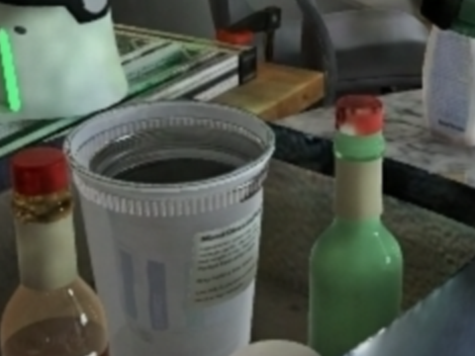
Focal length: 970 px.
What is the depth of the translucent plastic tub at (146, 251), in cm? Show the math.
Real size ≈ 9.4 cm
Edges: (87, 243), (258, 243)
Apparent size = 258 - 87 = 171 px
Distance from the camera = focal length × real size / apparent size = 970 × 9.4 / 171 = 53.3 cm
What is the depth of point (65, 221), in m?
0.428
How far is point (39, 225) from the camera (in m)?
0.421
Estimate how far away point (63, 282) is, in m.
0.435
